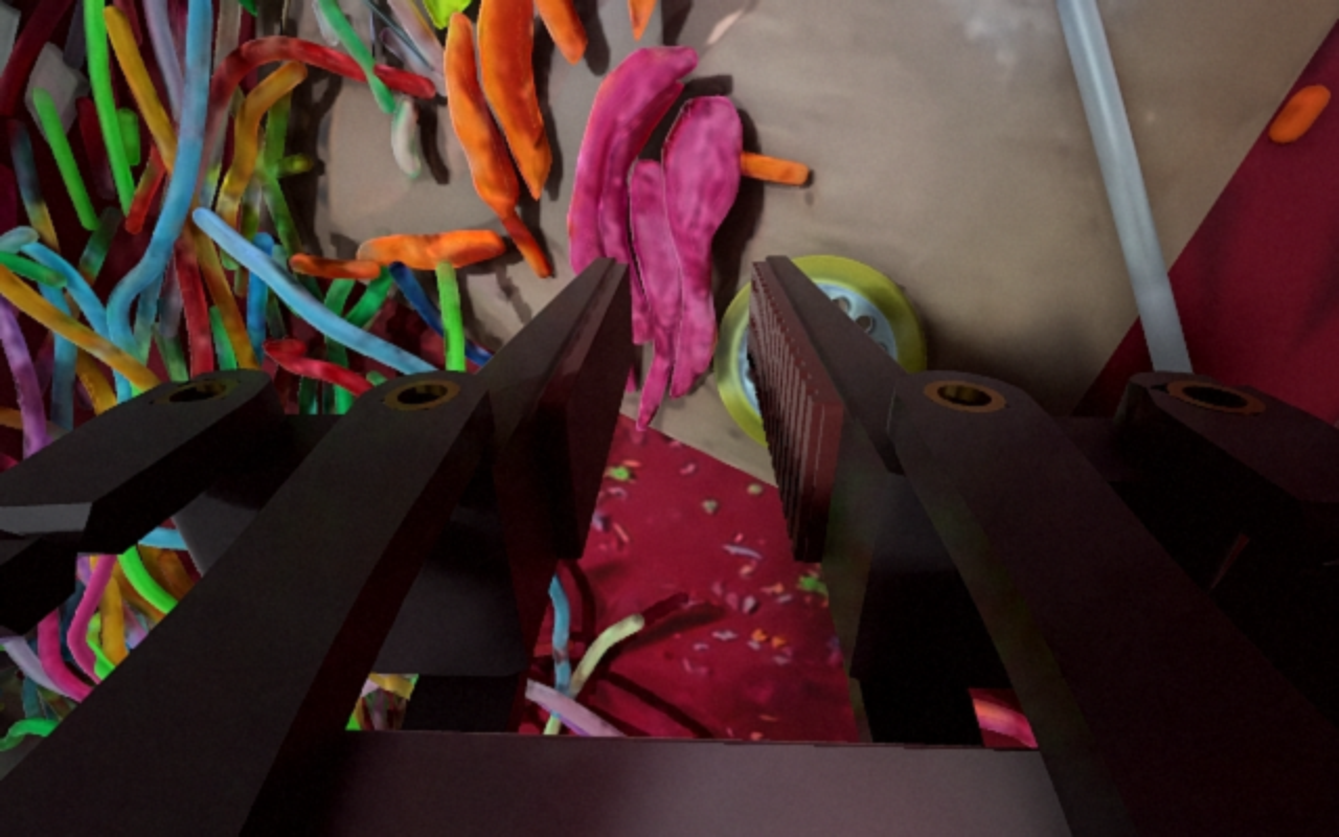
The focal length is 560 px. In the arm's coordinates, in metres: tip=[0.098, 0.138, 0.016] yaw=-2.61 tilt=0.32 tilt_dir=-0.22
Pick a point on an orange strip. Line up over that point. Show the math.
Orange strip: at (471, 122)
Going straight down, the gripper lands at: (737, 296)
Offset right in the image ≈ -0.086 m
Offset up in the image ≈ 0.054 m
Image right, in the arm's axes = (cos(yaw), sin(yaw)) = (cos(-2.61), sin(-2.61)) = (-0.862, -0.507)
Image up, in the arm's axes = (-sin(yaw), cos(yaw)) = (0.507, -0.862)
Move = offset right × image right + offset up × image up = -0.086 × (-0.862, -0.507) + 0.054 × (0.507, -0.862) = (0.102, -0.003) m
Goal = tip + move = (0.098, 0.138) + (0.102, -0.003) = (0.200, 0.135) m
Distance to move = √(0.102² + (-0.003)²) = 0.102 m
Already lined up (within 0.02 m)? 0.102 ≥ 0.02, so no
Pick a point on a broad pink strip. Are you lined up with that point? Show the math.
Broad pink strip: at (710, 181)
Going straight down, the gripper lands at: (737, 296)
Offset right in the image ≈ -0.007 m
Offset up in the image ≈ 0.033 m
Image right, in the arm's axes = (cos(yaw), sin(yaw)) = (cos(-2.61), sin(-2.61)) = (-0.862, -0.507)
Image up, in the arm's axes = (-sin(yaw), cos(yaw)) = (0.507, -0.862)
Move = offset right × image right + offset up × image up = -0.007 × (-0.862, -0.507) + 0.033 × (0.507, -0.862) = (0.023, -0.025) m
Goal = tip + move = (0.098, 0.138) + (0.023, -0.025) = (0.121, 0.113) m
Distance to move = √(0.023² + (-0.025)²) = 0.034 m
Lined up (within 0.02 m)? 0.034 ≥ 0.02, so no
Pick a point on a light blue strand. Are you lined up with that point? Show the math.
Light blue strand: at (47, 256)
Going straight down, the gripper lands at: (737, 296)
Offset right in the image ≈ -0.249 m
Offset up in the image ≈ 0.013 m
Image right, in the arm's axes = (cos(yaw), sin(yaw)) = (cos(-2.61), sin(-2.61)) = (-0.862, -0.507)
Image up, in the arm's axes = (-sin(yaw), cos(yaw)) = (0.507, -0.862)
Move = offset right × image right + offset up × image up = -0.249 × (-0.862, -0.507) + 0.013 × (0.507, -0.862) = (0.221, 0.115) m
Goal = tip + move = (0.098, 0.138) + (0.221, 0.115) = (0.319, 0.253) m
Distance to move = √(0.221² + 0.115²) = 0.249 m
Lined up (within 0.02 m)? 0.249 ≥ 0.02, so no
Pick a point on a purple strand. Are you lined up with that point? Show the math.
Purple strand: at (32, 398)
Going straight down, the gripper lands at: (737, 296)
Offset right in the image ≈ -0.253 m
Offset up in the image ≈ -0.037 m
Image right, in the arm's axes = (cos(yaw), sin(yaw)) = (cos(-2.61), sin(-2.61)) = (-0.862, -0.507)
Image up, in the arm's axes = (-sin(yaw), cos(yaw)) = (0.507, -0.862)
Move = offset right × image right + offset up × image up = -0.253 × (-0.862, -0.507) + (-0.037) × (0.507, -0.862) = (0.199, 0.160) m
Goal = tip + move = (0.098, 0.138) + (0.199, 0.160) = (0.297, 0.298) m
Distance to move = √(0.199² + 0.160²) = 0.255 m
Lined up (within 0.02 m)? 0.255 ≥ 0.02, so no
